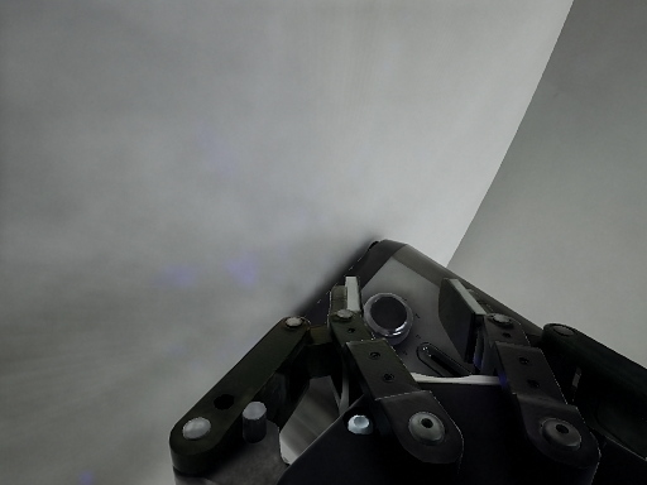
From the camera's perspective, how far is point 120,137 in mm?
79

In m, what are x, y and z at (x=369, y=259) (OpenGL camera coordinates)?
(0.030, -0.011, -0.217)

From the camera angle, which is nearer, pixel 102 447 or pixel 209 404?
pixel 209 404

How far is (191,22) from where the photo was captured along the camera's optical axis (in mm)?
79

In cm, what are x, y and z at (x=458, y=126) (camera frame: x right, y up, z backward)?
(11.1, 9.5, -27.3)

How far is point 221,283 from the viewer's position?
0.135 meters

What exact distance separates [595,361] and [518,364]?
2.9 centimetres

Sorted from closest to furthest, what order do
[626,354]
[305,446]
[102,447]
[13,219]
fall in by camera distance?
[13,219]
[102,447]
[305,446]
[626,354]

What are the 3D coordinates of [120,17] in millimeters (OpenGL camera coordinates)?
(-41, 46, -68)

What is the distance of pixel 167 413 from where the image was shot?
15.0cm

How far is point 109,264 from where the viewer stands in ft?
0.304

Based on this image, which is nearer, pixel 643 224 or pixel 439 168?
pixel 439 168

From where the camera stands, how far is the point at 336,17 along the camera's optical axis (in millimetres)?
113

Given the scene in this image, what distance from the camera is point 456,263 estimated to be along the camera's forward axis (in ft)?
2.282

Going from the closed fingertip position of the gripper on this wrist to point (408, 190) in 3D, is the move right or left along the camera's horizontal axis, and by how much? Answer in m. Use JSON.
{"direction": "right", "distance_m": 0.028}

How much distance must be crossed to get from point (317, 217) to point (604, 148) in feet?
2.267

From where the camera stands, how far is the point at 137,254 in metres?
0.098

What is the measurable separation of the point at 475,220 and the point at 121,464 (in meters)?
0.692

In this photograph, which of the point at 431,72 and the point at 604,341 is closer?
the point at 431,72

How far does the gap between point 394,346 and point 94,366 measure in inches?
5.26

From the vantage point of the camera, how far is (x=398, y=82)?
16.6 centimetres

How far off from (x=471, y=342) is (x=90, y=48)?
14.5 cm

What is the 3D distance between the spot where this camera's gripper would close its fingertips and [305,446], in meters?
0.092

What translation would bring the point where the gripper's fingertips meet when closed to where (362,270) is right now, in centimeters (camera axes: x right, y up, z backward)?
(-1.3, 0.8, -4.3)

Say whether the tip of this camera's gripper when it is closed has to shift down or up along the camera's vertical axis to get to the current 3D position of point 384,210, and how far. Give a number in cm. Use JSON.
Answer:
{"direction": "up", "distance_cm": 4.9}

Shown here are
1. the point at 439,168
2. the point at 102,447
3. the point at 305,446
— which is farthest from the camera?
the point at 439,168

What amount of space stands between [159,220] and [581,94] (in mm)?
803
